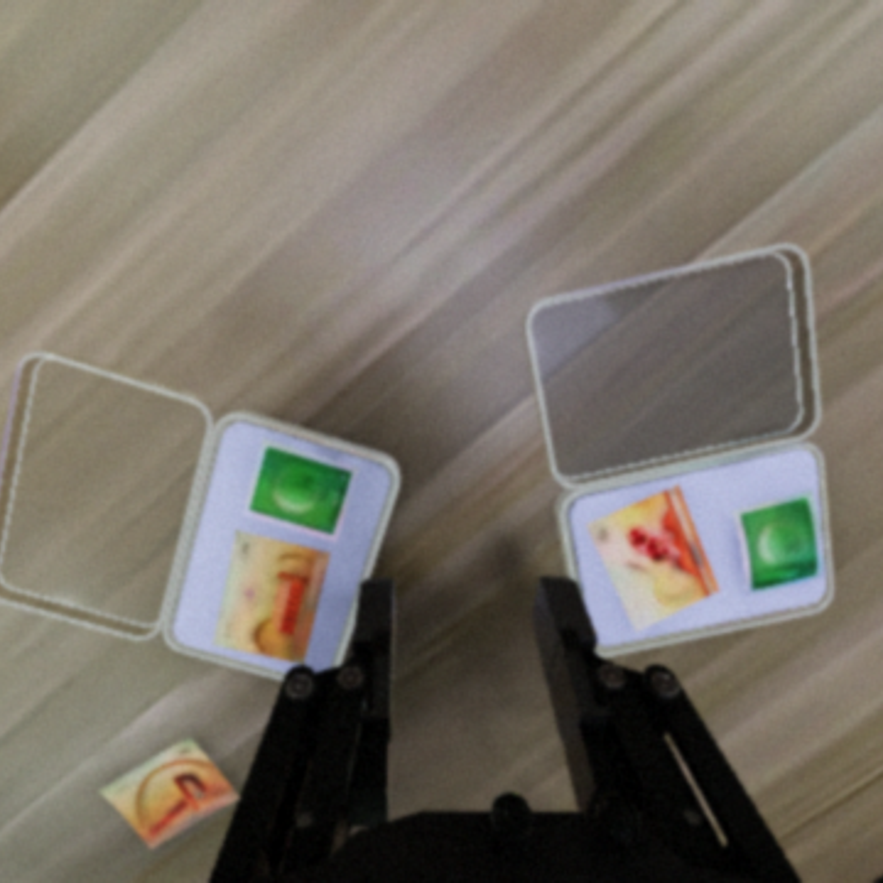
How far off is the point at [47, 710] from the hand's fingertips?
a: 4 in
b: 2 in
c: 6 in
d: 10 in
Answer: c
With 0.8 in more along my pointing direction, would I still be short of the hinged plastic container at [136, 543]?
a: No
b: Yes
Answer: b
depth from camera for the green stamp at [288, 491]
a: 3 in
b: 6 in
Answer: b
camera to the orange stamp at [285, 577] distance pls
a: 13 in
b: 3 in
c: 28 in
d: 6 in
Answer: d
